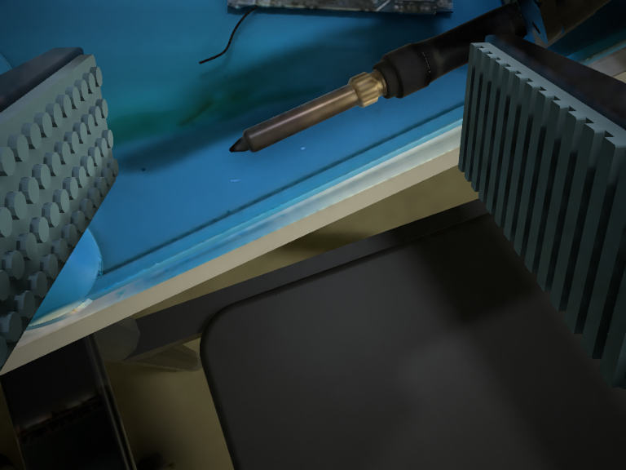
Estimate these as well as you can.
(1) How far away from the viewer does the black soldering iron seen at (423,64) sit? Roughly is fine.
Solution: approximately 21 cm
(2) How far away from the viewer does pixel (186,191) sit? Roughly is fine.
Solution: approximately 23 cm
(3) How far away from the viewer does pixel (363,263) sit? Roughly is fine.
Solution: approximately 53 cm
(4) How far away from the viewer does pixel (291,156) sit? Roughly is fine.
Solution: approximately 24 cm
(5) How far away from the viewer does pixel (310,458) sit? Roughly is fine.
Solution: approximately 49 cm
